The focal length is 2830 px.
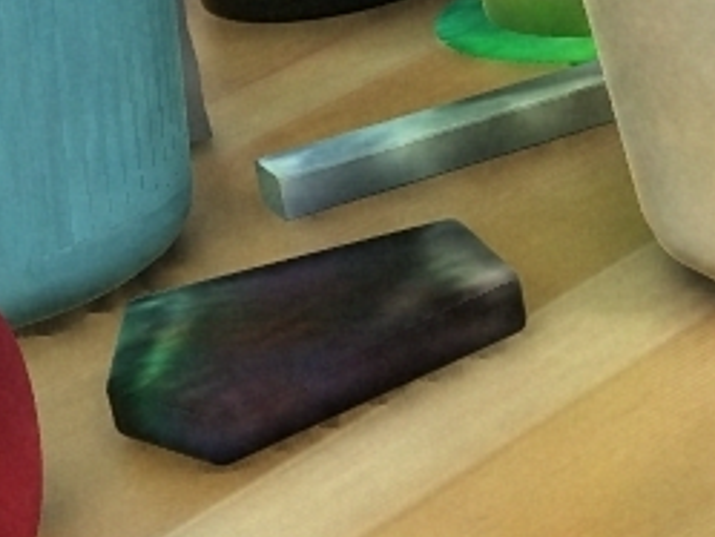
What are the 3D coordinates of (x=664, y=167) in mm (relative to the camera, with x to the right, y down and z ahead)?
(44, -14, 402)

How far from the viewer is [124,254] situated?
1.483ft

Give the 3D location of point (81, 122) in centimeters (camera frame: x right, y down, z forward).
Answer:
(-4.2, -2.2, 43.9)

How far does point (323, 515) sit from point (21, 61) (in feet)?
0.33

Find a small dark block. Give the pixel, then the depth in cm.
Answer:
[334,357], 39.3 cm

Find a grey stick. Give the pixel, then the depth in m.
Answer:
(343, 173), 0.476 m

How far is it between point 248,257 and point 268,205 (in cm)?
2.2

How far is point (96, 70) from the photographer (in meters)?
0.44

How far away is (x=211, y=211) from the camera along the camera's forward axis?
489 mm

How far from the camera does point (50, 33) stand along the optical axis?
0.43m

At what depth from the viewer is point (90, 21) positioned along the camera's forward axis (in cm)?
43.5

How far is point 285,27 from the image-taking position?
588 millimetres

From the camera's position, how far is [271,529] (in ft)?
1.20

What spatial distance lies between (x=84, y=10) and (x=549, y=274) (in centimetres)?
8.1

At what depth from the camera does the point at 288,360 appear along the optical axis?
39.4cm
